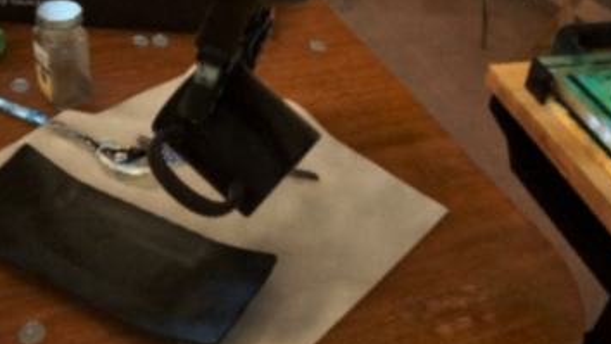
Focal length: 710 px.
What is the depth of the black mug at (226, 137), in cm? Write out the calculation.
Real size ≈ 10.6 cm
Opposite edges: (173, 198), (270, 89)
Size in pixels = √((270 − 173)² + (198 − 89)²) = 146 px
Distance = focal length × real size ÷ size in pixels = 710 × 10.6 ÷ 146 = 51.5 cm
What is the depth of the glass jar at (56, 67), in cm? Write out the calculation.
Real size ≈ 5.1 cm
Opposite edges: (38, 69), (89, 64)
Size in pixels = √((89 − 38)² + (69 − 64)²) = 51 px
Distance = focal length × real size ÷ size in pixels = 710 × 5.1 ÷ 51 = 71.0 cm
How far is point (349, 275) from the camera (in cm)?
60.0
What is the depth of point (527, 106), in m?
0.773
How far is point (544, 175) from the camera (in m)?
0.737
